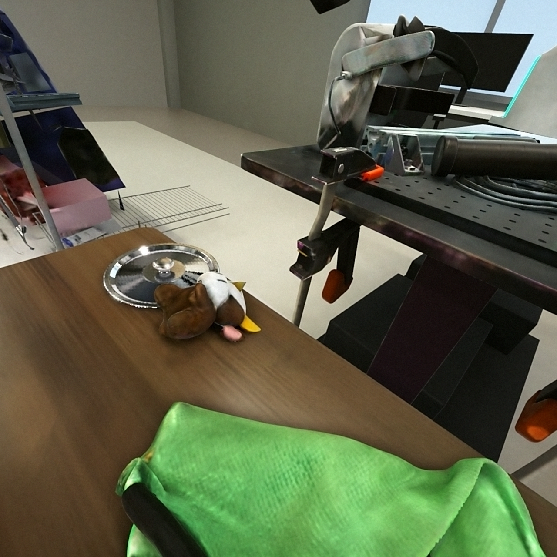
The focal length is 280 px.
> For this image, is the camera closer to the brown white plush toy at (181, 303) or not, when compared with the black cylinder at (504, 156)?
Yes.
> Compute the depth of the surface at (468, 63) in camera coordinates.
15.8 inches.
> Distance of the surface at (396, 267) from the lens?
67.2 inches.
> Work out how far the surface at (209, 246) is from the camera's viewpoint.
64.9 inches.
